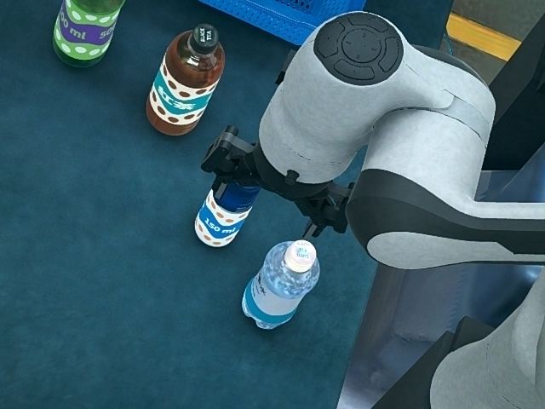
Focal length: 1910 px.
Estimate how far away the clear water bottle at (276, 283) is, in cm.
202.2
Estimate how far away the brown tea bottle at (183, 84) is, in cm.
210.8
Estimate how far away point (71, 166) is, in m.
2.15
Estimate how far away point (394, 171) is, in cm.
153.7
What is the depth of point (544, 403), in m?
1.80
